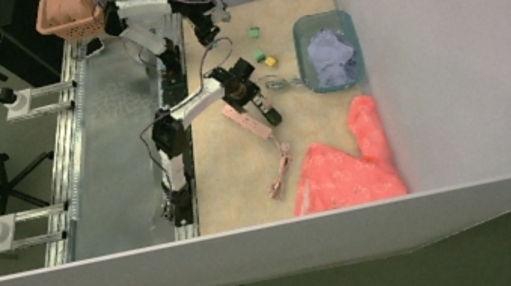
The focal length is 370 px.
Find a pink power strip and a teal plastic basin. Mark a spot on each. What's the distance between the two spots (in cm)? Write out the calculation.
Pink power strip: at (261, 131), depth ≈ 142.4 cm
Teal plastic basin: at (335, 17), depth ≈ 153.9 cm
Difference in the image plane ≈ 56.8 cm
Depth difference = 153.9 - 142.4 = 11.5 cm
Distance = sqrt(difference in the image plane^2 + depth difference^2) = sqrt(56.8^2 + 11.5^2) = 58.0 cm
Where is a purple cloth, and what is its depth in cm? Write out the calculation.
Location: (332, 50)
Opposite edges: (309, 60), (355, 54)
Size in the image = sqrt((355 - 309)^2 + (60 - 54)^2) = 46 px
Actual size ≈ 18.2 cm
Distance from the camera = focal length * actual size / size in the image = 370 * 18.2 / 46 = 146.4 cm
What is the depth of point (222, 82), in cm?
111.4
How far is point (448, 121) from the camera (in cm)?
75.8
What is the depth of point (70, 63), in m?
1.772
